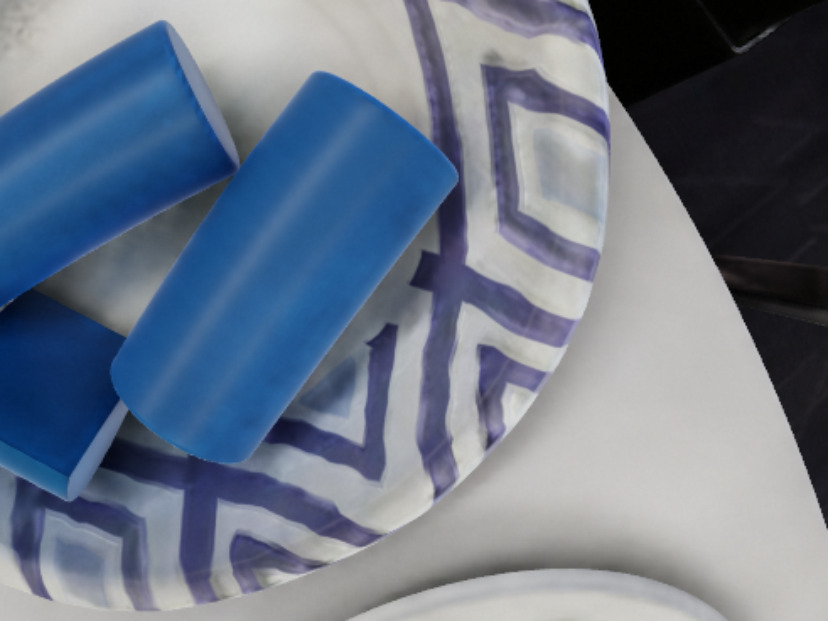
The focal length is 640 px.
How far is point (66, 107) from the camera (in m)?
0.081
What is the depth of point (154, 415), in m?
0.094
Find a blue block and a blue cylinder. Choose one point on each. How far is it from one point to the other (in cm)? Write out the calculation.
Blue block: at (56, 437), depth ≈ 9.3 cm
Blue cylinder: at (203, 397), depth ≈ 9.4 cm
Offset across the image ≈ 2.6 cm
Depth offset = 9.4 - 9.3 = 0.1 cm
Distance = √(offset across the image² + depth offset²) = √(2.6² + 0.1²) = 2.6 cm
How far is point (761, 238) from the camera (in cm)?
85.5
